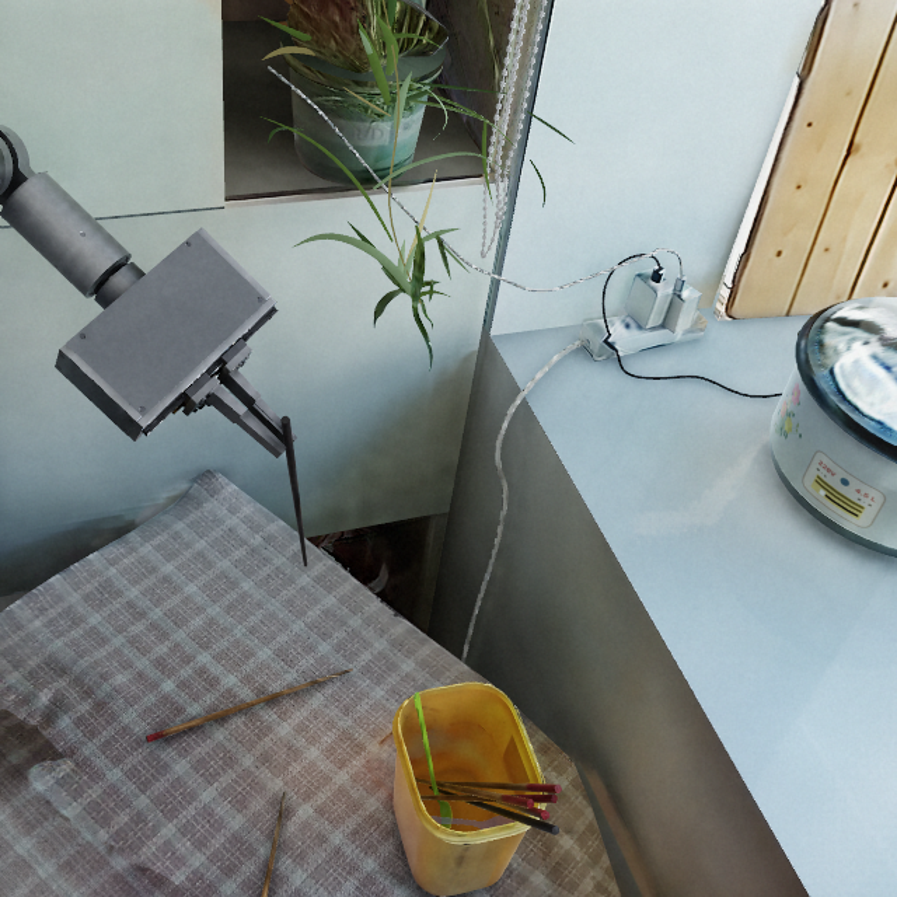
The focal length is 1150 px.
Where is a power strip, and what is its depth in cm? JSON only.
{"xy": [659, 313], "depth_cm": 136.5}
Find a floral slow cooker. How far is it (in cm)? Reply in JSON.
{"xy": [817, 429], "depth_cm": 114.9}
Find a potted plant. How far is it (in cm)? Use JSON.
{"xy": [355, 49], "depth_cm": 105.8}
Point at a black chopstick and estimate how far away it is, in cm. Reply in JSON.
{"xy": [290, 447], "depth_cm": 89.8}
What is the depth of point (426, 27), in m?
1.098
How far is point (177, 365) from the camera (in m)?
0.864
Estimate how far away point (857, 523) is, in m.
1.155
